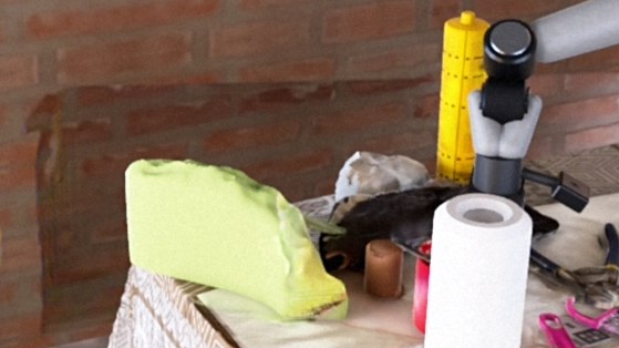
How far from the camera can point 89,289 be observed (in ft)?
10.40

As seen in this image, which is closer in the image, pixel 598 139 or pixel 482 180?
pixel 482 180

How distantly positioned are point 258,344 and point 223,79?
4.758 ft

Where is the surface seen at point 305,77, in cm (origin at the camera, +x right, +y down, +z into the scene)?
(-0.9, -20.8, 320.5)

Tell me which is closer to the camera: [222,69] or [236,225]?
[236,225]

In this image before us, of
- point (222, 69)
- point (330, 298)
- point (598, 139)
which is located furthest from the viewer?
point (598, 139)

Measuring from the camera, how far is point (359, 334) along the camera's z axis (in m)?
1.75

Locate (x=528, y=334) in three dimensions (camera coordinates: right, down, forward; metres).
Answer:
(0.253, 0.185, 1.772)

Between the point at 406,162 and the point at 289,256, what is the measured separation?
0.993ft

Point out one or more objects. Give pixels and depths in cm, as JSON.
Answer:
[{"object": "tile nippers", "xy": [598, 280], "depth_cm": 185.9}, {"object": "light green bag", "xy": [277, 259], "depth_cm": 176.0}, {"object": "crumpled white bag", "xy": [375, 182], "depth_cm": 195.4}]

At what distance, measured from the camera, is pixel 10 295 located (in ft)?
10.13

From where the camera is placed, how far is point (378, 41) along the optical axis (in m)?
3.25

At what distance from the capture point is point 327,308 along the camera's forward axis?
1770 mm

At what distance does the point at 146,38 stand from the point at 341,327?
1.36 m

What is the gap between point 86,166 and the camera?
3048mm

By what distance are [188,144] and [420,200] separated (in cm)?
126.9

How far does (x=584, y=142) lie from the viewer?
3.65 metres

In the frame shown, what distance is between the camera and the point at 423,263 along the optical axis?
67.72 inches
